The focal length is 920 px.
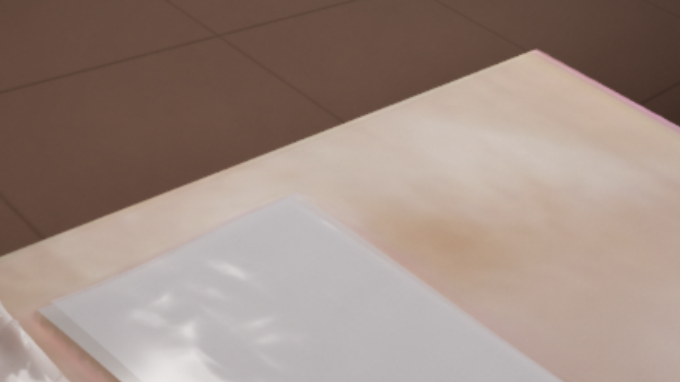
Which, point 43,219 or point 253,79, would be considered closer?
point 43,219

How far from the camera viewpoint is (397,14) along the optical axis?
6.655 feet

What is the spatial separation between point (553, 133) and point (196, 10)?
1468mm

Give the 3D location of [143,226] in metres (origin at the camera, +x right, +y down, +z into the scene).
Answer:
(-0.073, 0.013, 0.338)

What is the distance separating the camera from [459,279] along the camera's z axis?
1.164ft

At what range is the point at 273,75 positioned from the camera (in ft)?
5.546

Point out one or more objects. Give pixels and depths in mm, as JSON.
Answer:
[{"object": "empty plastic bag", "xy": [124, 373], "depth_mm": 277}]

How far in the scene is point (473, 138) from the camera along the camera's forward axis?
1.454 ft

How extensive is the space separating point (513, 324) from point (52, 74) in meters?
1.334

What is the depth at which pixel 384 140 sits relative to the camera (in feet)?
1.392

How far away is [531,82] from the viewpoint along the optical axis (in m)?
0.506

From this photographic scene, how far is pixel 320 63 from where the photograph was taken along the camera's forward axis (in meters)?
1.770

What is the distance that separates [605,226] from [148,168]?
1056mm

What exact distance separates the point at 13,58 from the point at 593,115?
4.176 ft

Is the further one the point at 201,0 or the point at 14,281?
the point at 201,0

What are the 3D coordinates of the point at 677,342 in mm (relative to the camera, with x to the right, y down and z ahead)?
(127, 57, 354)

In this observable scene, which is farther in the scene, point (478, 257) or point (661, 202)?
point (661, 202)

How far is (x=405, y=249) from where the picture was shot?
362mm
